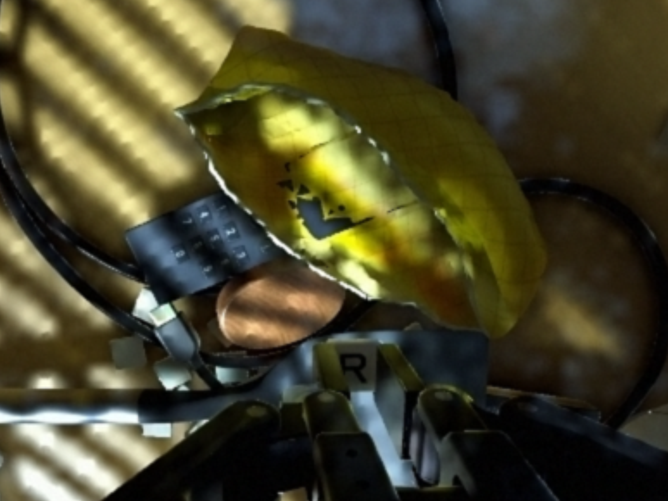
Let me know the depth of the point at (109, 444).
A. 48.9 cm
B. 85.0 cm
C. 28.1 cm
C.
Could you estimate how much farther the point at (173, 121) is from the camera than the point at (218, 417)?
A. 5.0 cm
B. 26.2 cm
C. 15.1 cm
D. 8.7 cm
C.
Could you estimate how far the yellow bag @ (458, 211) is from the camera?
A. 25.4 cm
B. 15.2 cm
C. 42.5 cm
A.
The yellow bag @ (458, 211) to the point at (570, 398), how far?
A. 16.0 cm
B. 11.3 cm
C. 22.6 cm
A.
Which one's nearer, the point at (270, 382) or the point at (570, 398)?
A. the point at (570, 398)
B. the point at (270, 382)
B.
